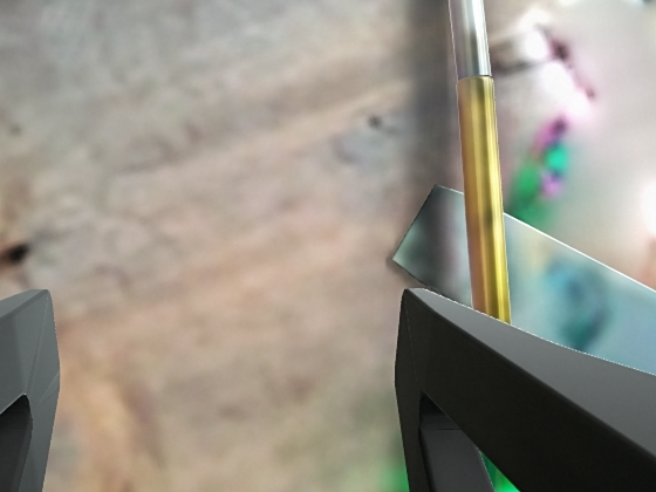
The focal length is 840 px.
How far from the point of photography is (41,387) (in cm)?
9.8

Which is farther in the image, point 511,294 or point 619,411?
point 511,294

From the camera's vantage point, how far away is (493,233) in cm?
17.1

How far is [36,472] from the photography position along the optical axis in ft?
0.314

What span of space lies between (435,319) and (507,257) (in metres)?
0.099

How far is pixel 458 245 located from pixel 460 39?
0.043 m

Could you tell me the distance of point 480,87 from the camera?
0.173m

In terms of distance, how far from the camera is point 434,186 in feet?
0.595

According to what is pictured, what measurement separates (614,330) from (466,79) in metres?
0.063

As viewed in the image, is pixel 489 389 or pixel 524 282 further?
pixel 524 282

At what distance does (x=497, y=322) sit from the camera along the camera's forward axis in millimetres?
84

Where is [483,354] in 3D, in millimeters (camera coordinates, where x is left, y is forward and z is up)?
(-13, 74, -9)

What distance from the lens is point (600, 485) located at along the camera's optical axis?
0.176 ft

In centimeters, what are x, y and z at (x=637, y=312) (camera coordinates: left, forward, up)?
(-6.6, 18.8, -1.4)

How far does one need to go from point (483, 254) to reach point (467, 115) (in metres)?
0.028

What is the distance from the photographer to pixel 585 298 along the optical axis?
18.6 centimetres

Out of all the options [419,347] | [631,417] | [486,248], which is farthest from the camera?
[486,248]

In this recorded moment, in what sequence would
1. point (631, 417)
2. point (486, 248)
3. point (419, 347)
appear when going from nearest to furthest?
point (631, 417) < point (419, 347) < point (486, 248)

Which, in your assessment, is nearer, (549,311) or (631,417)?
(631,417)

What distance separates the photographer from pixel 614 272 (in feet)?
0.615

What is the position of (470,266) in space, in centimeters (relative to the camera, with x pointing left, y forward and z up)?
(-2.8, 17.4, -0.4)

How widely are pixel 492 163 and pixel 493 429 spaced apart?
106mm
